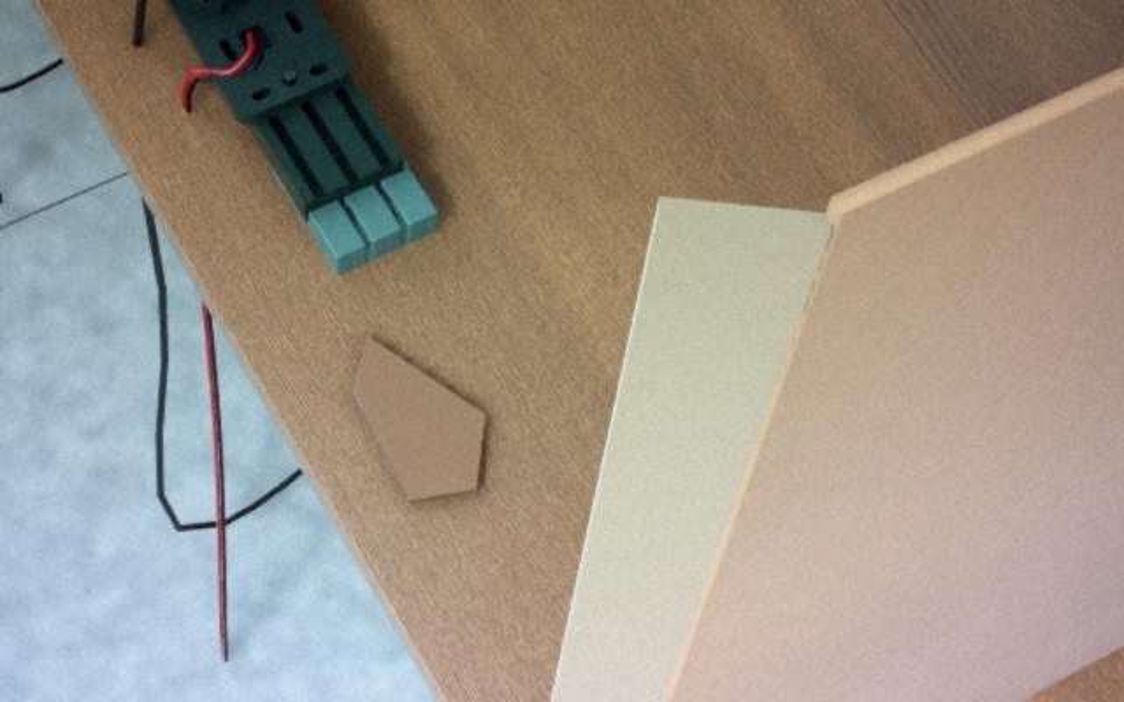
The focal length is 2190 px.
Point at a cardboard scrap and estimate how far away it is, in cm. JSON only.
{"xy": [432, 432], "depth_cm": 113.1}
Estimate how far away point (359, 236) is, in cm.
116.6
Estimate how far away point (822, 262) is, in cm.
47.4
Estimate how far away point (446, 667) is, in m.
1.08
